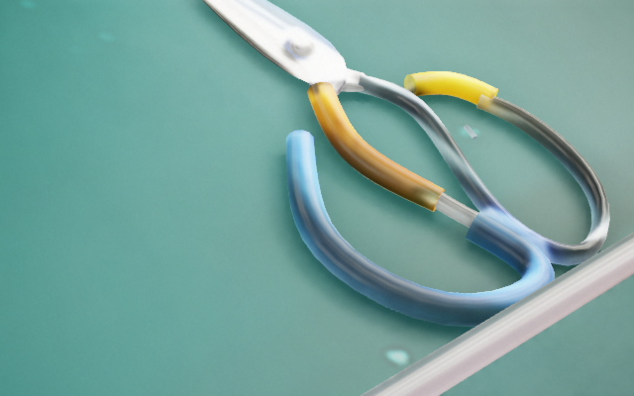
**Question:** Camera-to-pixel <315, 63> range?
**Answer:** 0.554 meters

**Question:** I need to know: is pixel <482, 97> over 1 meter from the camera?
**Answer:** No

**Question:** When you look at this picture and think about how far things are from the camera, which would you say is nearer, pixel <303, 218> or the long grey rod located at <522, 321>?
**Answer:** The long grey rod located at <522, 321>

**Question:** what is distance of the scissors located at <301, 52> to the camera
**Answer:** 0.556 meters

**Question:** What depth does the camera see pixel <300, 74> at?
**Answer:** 0.555 meters

